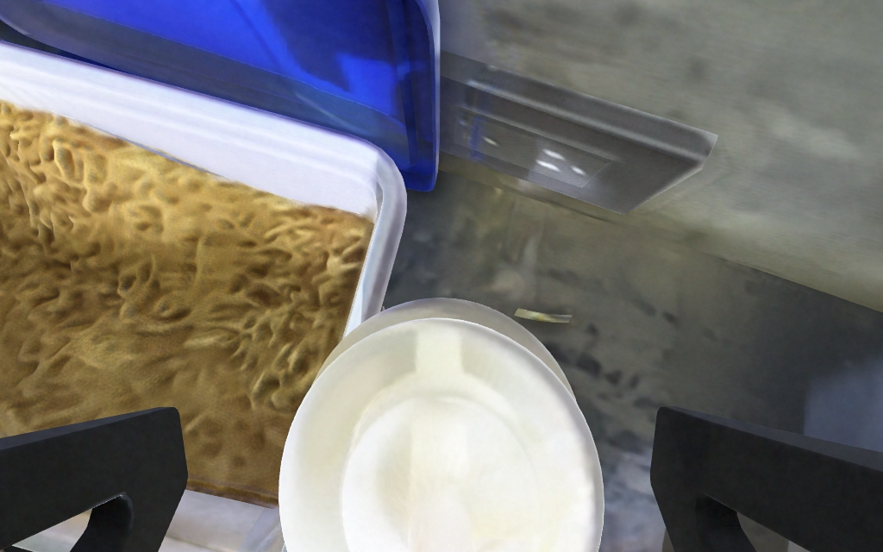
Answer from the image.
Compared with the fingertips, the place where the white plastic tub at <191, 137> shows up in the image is higher.
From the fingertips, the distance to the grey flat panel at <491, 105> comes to 14 centimetres.
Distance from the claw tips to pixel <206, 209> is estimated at 22 centimetres.
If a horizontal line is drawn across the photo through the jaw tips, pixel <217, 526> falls below it.
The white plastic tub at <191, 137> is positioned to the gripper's left.
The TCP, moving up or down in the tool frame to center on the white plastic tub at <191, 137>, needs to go 5 centimetres up.
